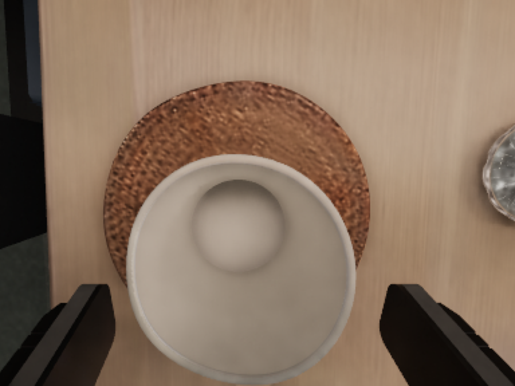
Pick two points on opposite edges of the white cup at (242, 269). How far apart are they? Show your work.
Physical size: about 7.1 cm
Endpoints: (126, 269), (355, 269)
Size in the image = 355 - 126 = 229 px
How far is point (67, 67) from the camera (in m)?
0.171
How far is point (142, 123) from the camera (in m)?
0.168
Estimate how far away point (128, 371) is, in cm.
18.8
